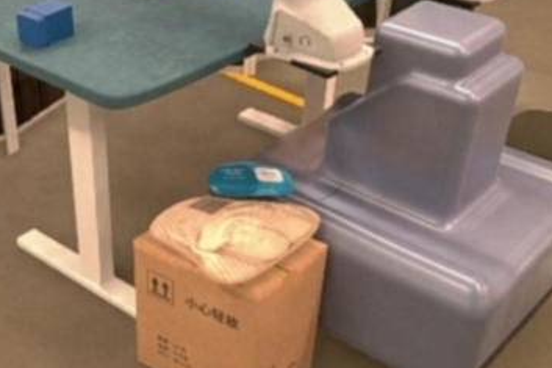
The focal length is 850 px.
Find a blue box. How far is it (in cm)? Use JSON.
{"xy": [32, 25], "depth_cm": 169.5}
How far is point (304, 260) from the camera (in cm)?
177.2
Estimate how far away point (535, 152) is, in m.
2.573
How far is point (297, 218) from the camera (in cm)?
180.3
